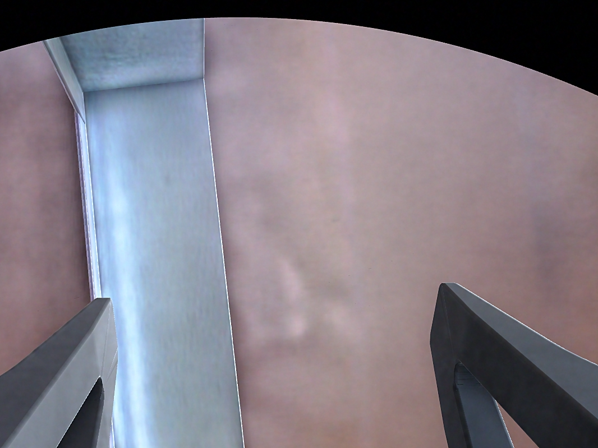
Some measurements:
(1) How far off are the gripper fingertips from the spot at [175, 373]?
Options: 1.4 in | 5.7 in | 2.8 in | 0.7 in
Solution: 2.8 in
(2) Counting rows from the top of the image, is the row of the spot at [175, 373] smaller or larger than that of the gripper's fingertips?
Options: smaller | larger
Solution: larger
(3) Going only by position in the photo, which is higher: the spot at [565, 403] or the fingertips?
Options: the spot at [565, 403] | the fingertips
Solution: the fingertips
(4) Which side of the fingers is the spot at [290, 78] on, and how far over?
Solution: Right by 0.3 in.
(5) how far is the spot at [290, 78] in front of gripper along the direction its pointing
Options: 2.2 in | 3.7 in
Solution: 3.7 in
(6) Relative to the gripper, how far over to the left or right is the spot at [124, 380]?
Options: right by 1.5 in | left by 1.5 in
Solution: left by 1.5 in
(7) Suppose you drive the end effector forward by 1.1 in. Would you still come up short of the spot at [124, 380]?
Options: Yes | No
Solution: Yes
